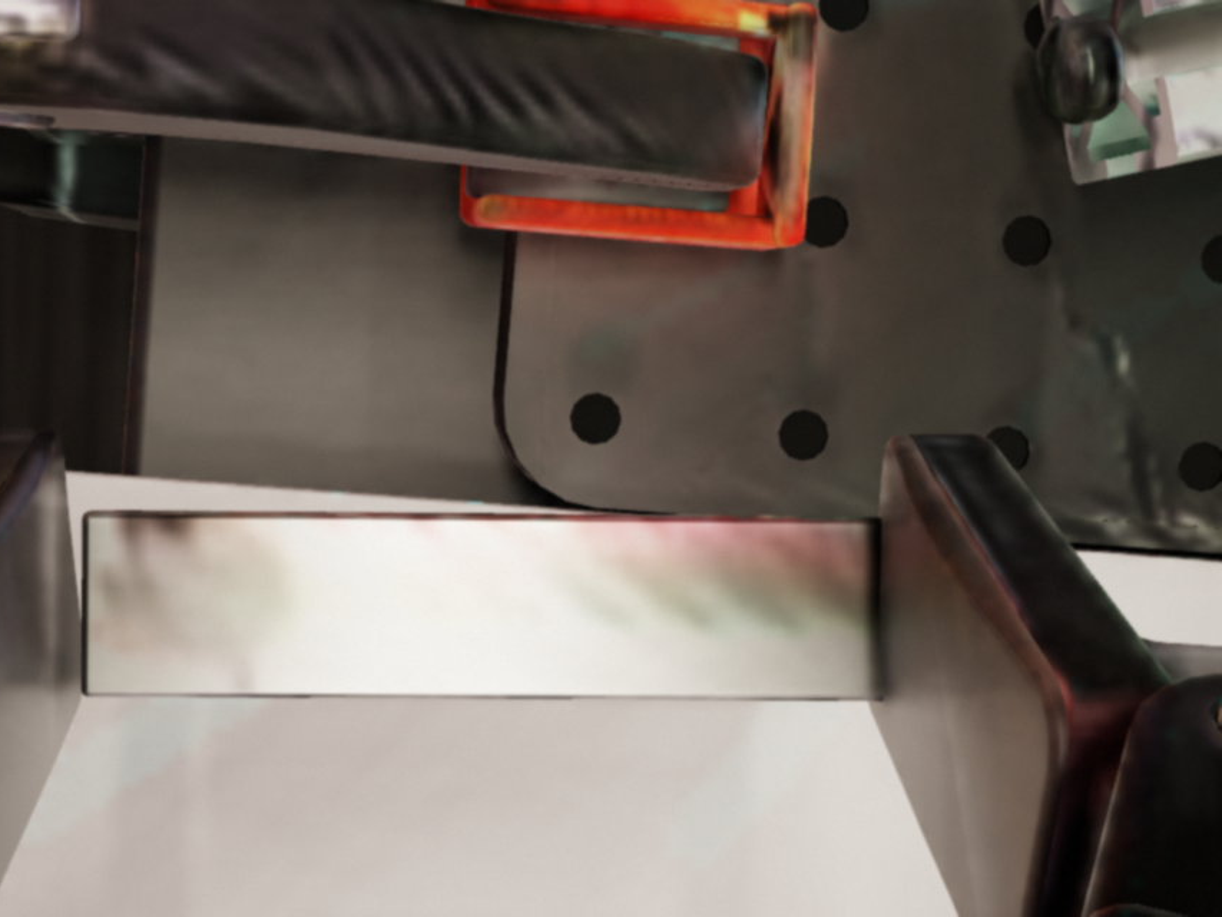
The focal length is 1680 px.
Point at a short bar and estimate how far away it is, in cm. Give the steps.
Position in the image: (754, 629)
Opposite edges: (81, 603), (879, 608)
Span in the image = √((879 − 81)² + (608 − 603)²) = 798 px
Physical span ≈ 5.6 cm
Depth = focal length × physical span ÷ span in the image = 1680 × 5.6 ÷ 798 = 11.8 cm
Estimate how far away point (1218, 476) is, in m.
0.21
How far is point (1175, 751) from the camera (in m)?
0.07
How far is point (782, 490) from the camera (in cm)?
20.1
